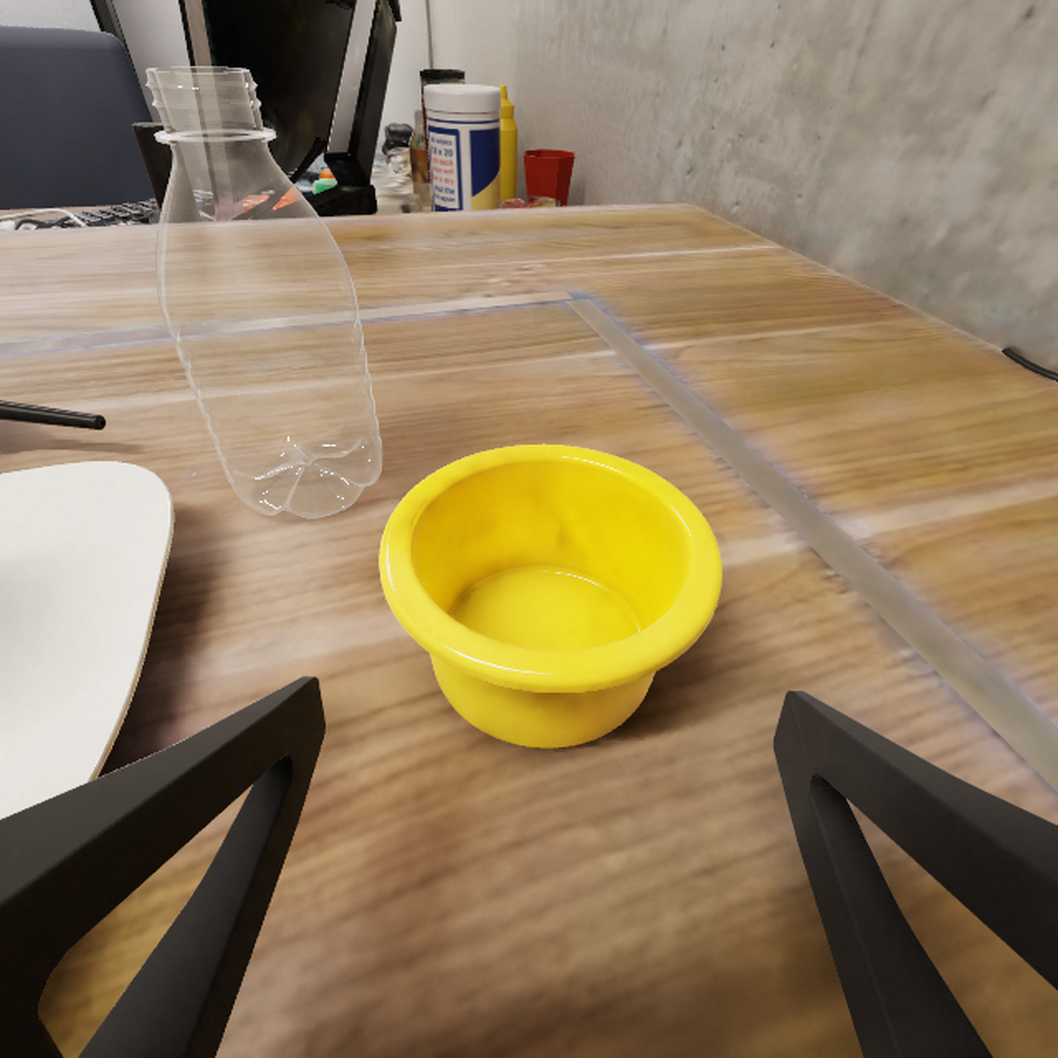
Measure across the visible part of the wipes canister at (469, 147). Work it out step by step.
Actual size ≈ 10.2 cm
Endpoints: (428, 147), (500, 147)
Size in pixels = 500 - 428 = 72 px
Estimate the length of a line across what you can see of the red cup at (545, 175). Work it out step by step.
Actual size ≈ 6.7 cm
Endpoints: (525, 172), (570, 179)
Size in pixels = sqrt((570 - 525)^2 + (179 - 172)^2) = 46 px
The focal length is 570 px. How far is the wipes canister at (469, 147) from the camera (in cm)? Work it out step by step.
Depth = focal length * actual size / size in pixels = 570 * 10.2 / 72 = 80.8 cm
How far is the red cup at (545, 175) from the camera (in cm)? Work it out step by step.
Depth = focal length * actual size / size in pixels = 570 * 6.7 / 46 = 83.0 cm
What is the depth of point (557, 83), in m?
0.94
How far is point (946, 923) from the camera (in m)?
0.12
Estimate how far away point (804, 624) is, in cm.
18.7
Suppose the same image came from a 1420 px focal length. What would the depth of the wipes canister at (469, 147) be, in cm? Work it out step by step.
Depth = focal length * actual size / size in pixels = 1420 * 10.2 / 72 = 201.2 cm
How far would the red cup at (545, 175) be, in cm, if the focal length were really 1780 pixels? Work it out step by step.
Depth = focal length * actual size / size in pixels = 1780 * 6.7 / 46 = 259.3 cm
